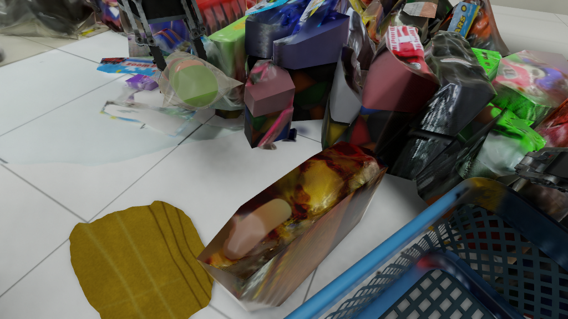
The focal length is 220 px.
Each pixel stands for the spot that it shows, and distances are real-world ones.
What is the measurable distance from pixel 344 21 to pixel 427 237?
370 millimetres

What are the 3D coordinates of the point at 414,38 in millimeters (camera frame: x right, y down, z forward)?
(245, -227, 409)

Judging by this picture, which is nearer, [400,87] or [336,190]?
[336,190]

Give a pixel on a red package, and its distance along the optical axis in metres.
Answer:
(397, 66), 0.352 metres

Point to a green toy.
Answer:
[206,88]

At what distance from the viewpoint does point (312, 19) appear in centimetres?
40.4

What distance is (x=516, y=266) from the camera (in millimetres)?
300

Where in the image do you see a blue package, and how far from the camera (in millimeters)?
(328,35), 390 millimeters

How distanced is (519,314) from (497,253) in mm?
85

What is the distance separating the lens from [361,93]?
0.415m

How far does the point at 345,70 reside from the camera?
0.403 metres

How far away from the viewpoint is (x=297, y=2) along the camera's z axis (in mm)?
442

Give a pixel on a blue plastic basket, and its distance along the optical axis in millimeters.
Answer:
(471,190), 292 millimeters

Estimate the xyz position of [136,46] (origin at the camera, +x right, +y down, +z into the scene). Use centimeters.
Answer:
(-30.6, -23.4, 45.3)

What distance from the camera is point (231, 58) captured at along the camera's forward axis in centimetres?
44.7

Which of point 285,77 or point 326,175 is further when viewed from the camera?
point 285,77

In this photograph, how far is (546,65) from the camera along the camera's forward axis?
14.86 inches

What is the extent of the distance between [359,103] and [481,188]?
0.221 meters

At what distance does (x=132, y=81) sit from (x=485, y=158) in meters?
0.867

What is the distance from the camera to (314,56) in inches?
16.44

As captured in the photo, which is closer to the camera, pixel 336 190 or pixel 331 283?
pixel 331 283
